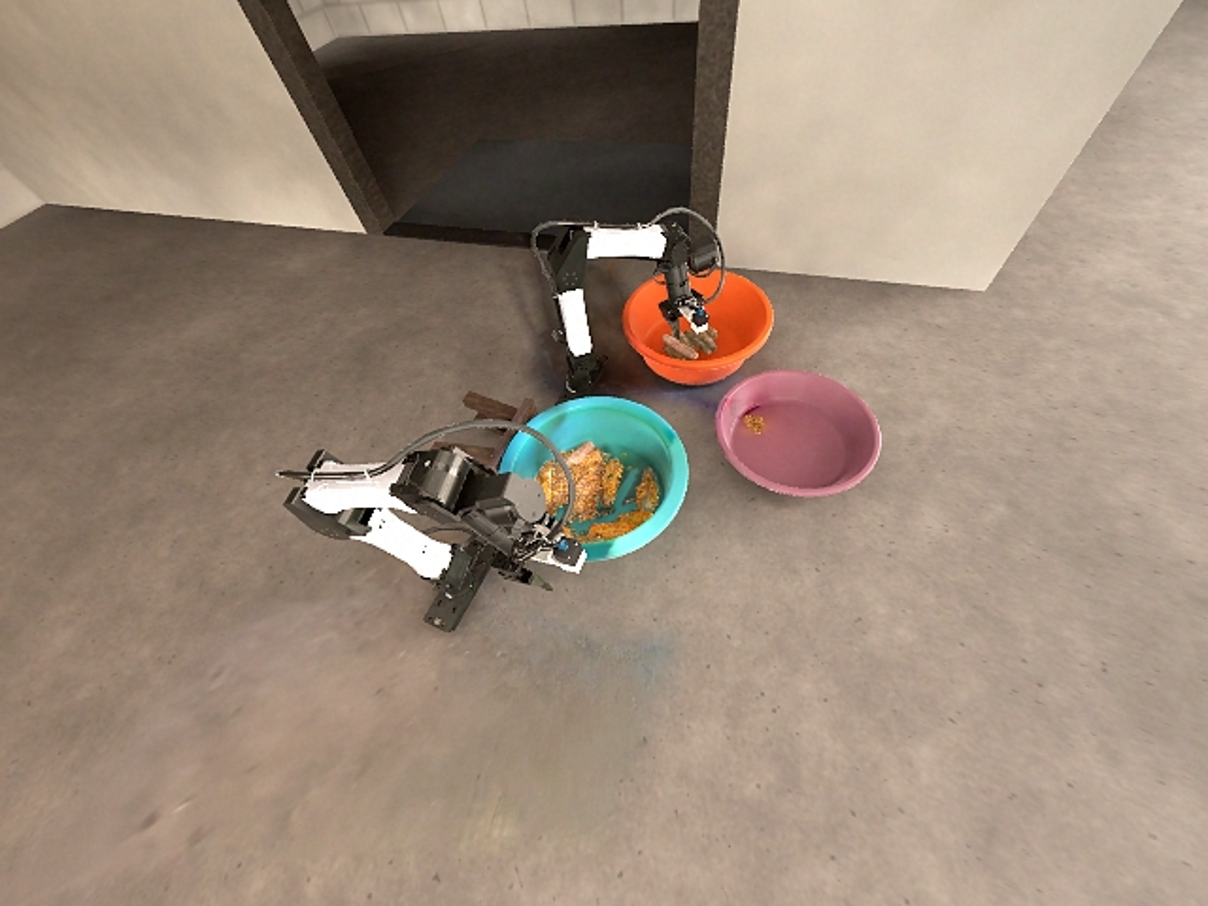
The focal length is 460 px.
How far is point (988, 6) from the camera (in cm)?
93.4
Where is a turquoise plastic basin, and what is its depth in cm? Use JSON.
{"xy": [576, 419], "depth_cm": 113.5}
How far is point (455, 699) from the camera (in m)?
0.904
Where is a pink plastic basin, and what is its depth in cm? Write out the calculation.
Pixel: (793, 450)
Edge pixels: (715, 433), (879, 433)
Size in the image = 879 − 715 = 164 px
True size ≈ 36.7 cm
Distance = focal length × true size / size in the image = 460 × 36.7 / 164 = 102.9 cm
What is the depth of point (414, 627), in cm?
99.3
